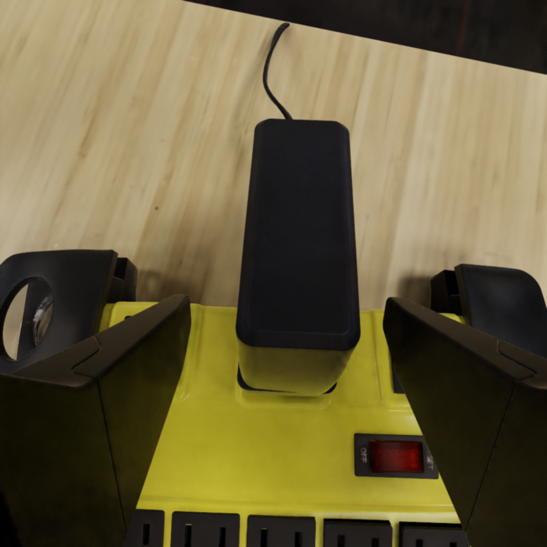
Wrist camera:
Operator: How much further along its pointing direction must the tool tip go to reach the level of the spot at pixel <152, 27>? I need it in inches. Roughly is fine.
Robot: 7 in
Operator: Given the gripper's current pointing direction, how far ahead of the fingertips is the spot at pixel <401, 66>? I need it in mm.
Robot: 168 mm
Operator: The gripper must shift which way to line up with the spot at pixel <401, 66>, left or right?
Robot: right
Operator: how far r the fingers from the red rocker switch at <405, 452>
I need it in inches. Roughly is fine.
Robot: 3 in
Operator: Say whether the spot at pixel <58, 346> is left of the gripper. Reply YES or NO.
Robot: YES
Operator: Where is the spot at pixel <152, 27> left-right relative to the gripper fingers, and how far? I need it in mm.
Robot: left by 77 mm
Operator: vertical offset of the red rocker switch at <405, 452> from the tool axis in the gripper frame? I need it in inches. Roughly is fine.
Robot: down by 3 in
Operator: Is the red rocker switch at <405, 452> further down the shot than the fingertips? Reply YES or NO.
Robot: YES
